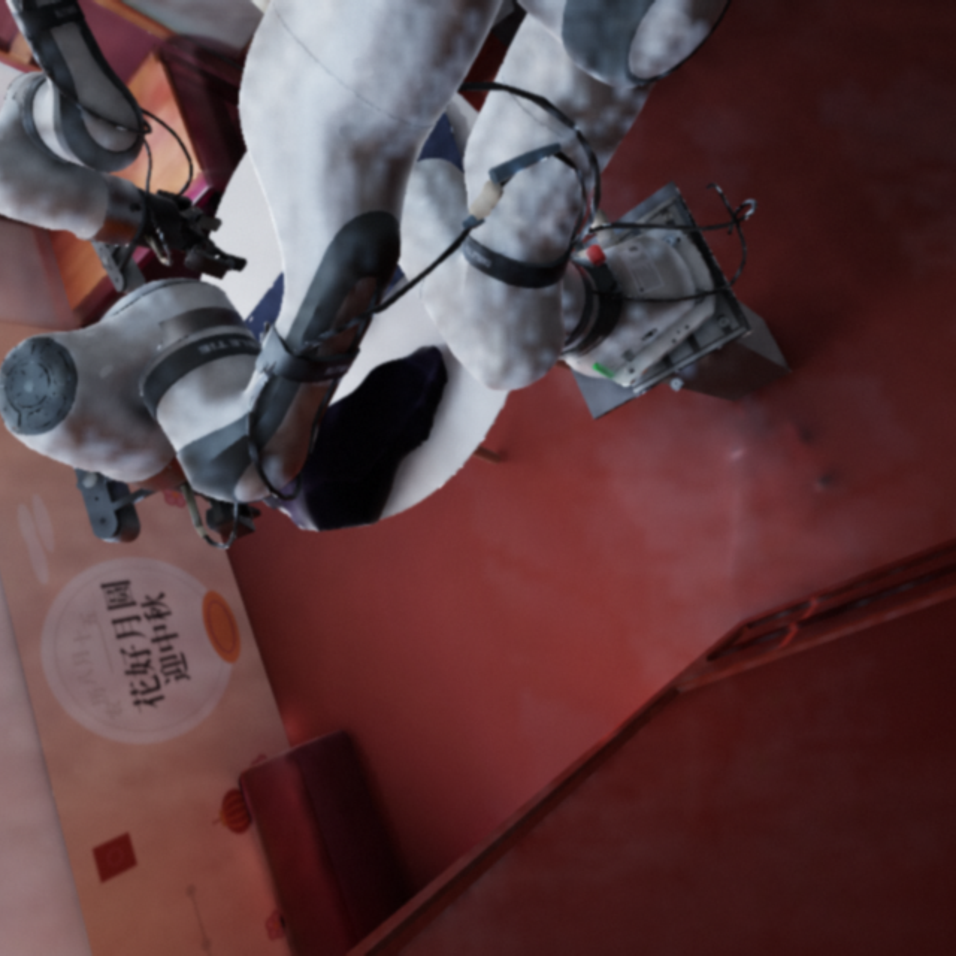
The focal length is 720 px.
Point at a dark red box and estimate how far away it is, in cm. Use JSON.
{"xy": [309, 786], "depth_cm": 209.3}
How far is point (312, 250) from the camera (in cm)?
42.6
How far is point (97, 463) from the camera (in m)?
0.543
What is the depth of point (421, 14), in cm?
36.1
